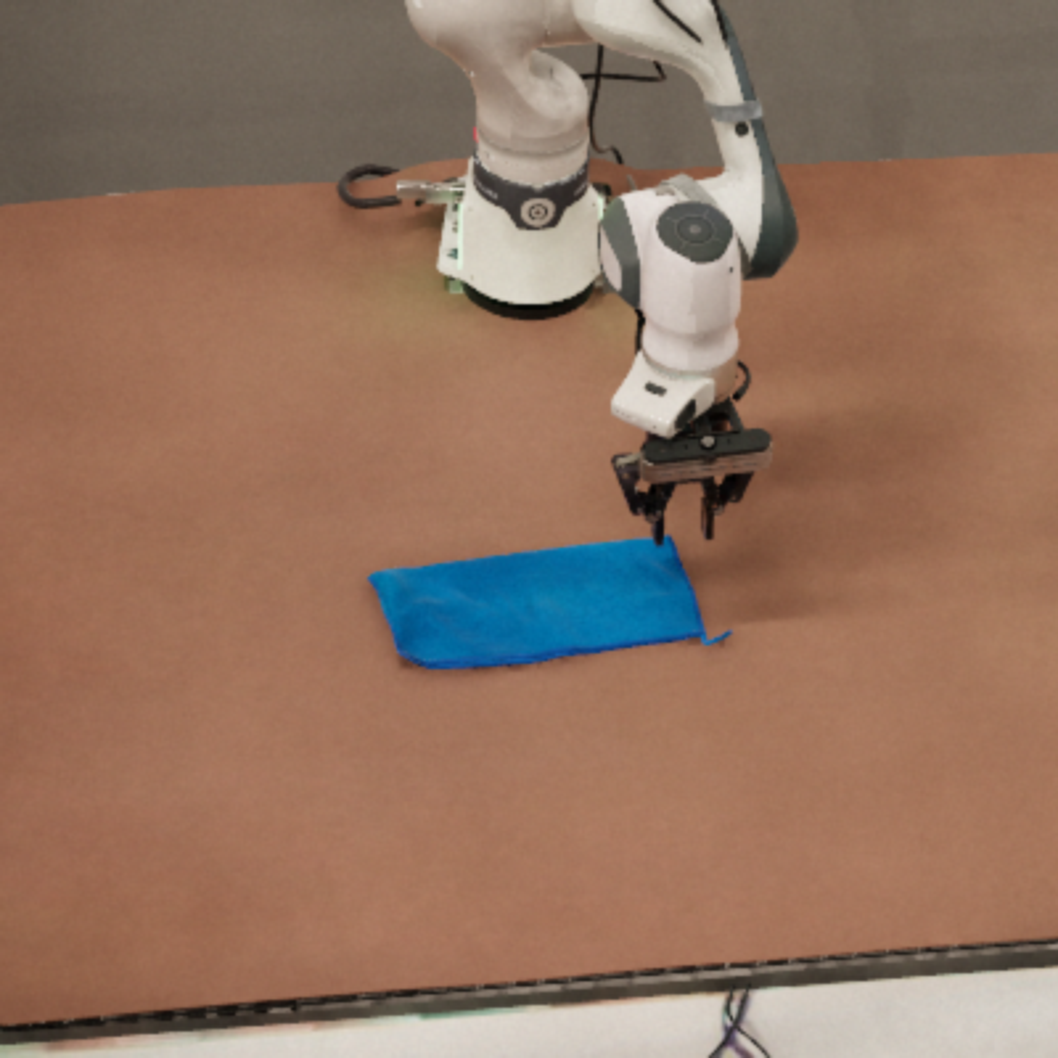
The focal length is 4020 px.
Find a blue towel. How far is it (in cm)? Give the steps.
Position in the image: (556, 593)
Edge pixels: (388, 621), (692, 589)
Size in pixels = sqrt((692 - 388)^2 + (621 - 589)^2) = 306 px
Real size ≈ 29.0 cm
Distance from the camera = focal length * real size / size in pixels = 4020 * 29.0 / 306 = 381.0 cm
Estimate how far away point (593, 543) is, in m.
3.88
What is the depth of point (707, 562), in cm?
387.4
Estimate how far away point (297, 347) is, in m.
4.09
